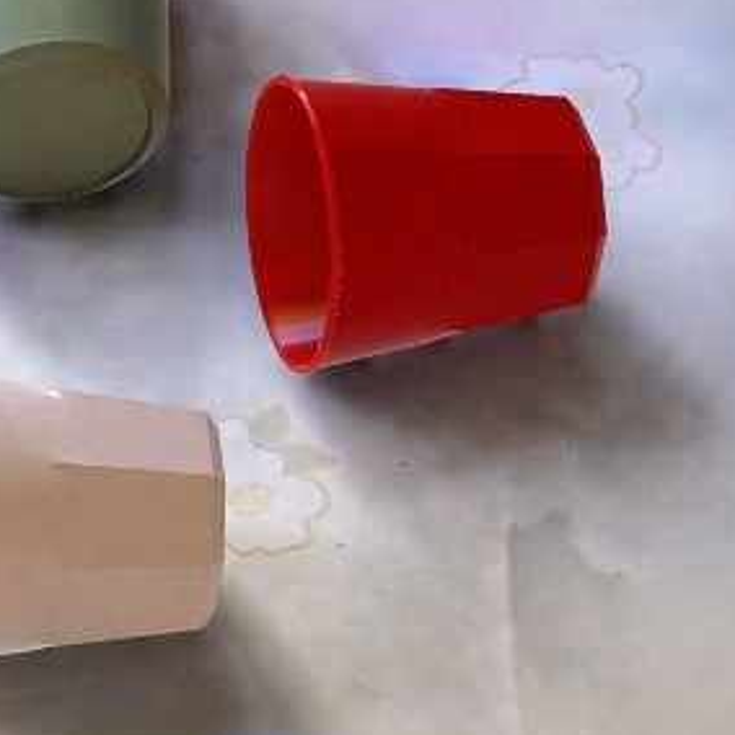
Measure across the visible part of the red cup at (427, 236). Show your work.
Real size ≈ 5.5 cm
Opposite edges: (427, 87), (427, 344)
Apparent size = 344 − 87 = 257 px
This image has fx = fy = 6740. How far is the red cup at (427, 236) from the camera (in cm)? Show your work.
Depth = focal length × real size / apparent size = 6740 × 5.5 / 257 = 144.2 cm
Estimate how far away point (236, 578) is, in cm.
142.5
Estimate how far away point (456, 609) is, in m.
1.418
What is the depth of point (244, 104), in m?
1.534
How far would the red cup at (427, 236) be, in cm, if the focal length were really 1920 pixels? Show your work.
Depth = focal length × real size / apparent size = 1920 × 5.5 / 257 = 41.1 cm
